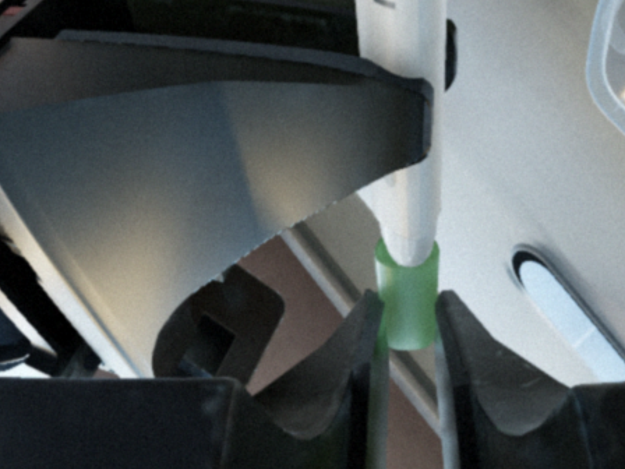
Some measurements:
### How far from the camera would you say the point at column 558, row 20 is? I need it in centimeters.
About 30.1 cm.

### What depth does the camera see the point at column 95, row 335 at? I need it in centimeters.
About 14.8 cm.

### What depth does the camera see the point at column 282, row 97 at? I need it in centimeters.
About 8.7 cm.

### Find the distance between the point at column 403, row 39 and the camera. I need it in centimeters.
About 7.8 cm.

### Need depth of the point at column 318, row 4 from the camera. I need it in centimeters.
About 9.8 cm.

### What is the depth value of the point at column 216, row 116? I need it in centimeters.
About 9.3 cm.

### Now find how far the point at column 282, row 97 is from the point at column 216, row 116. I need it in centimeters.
About 1.1 cm.

